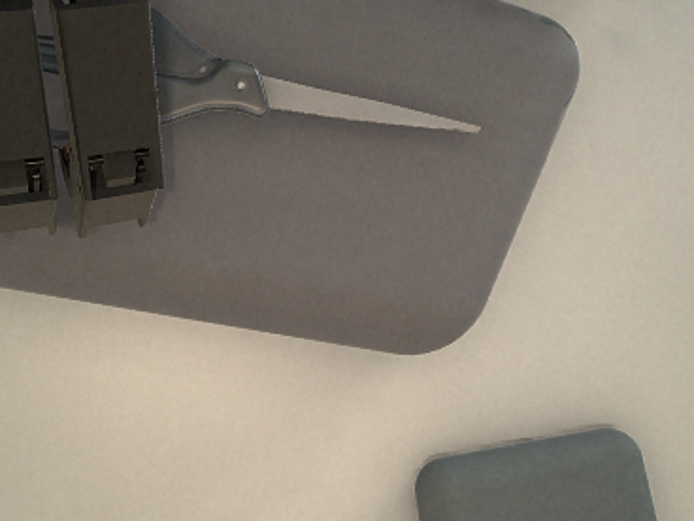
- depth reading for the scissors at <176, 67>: 32 centimetres.
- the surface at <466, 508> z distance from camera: 38 centimetres.
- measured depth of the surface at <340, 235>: 35 centimetres.
